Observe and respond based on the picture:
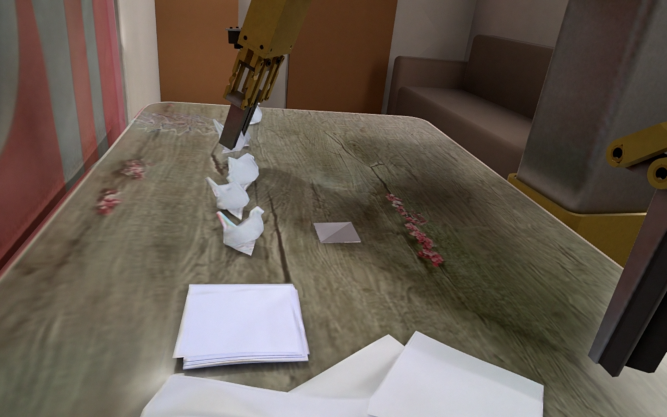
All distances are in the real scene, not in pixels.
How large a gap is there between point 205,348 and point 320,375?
3.18 inches

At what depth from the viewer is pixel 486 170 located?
0.743 m

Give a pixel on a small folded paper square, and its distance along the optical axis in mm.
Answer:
[344,231], 495 mm

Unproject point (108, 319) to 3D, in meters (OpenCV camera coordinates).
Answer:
(-0.168, 0.083, 0.336)

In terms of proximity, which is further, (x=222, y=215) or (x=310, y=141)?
(x=310, y=141)

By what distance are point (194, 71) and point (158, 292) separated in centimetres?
169.7

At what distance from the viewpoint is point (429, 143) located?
0.851 m

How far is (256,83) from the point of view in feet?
1.900

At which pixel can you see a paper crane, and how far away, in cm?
[235, 204], 51.5 cm

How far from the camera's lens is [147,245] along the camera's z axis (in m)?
0.433

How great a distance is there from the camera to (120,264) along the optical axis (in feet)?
1.315

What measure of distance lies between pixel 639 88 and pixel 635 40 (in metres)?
0.059

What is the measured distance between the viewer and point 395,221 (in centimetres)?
53.5

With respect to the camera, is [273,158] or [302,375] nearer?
[302,375]

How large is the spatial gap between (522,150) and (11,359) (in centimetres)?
216.1

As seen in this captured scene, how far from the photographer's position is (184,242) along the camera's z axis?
445mm

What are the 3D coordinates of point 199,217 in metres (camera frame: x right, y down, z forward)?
(-0.147, 0.009, 0.495)

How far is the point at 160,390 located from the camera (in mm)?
278

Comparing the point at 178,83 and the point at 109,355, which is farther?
the point at 178,83
